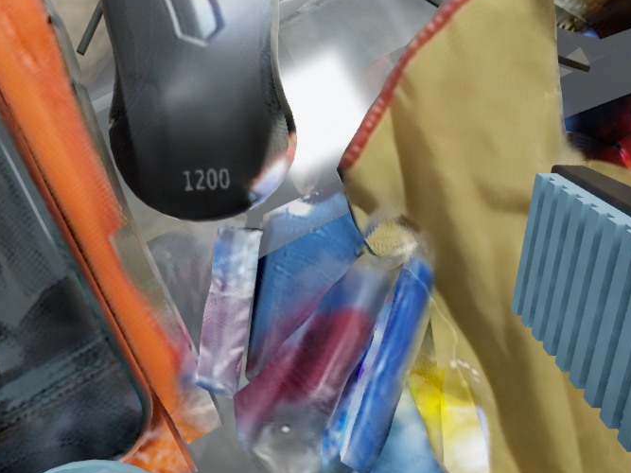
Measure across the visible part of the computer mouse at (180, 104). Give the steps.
Actual size ≈ 6.6 cm
Edge pixels: (109, 109), (286, 98)
Apparent size = √((286 - 109)² + (109 - 98)²) = 177 px
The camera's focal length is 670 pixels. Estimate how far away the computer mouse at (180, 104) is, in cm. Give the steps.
Depth = focal length · actual size / apparent size = 670 · 6.6 / 177 = 25.0 cm
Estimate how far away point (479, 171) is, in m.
0.200
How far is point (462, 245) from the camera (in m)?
0.214
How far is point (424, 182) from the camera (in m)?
0.220
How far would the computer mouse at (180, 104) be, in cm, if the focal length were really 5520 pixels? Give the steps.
Depth = focal length · actual size / apparent size = 5520 · 6.6 / 177 = 205.8 cm
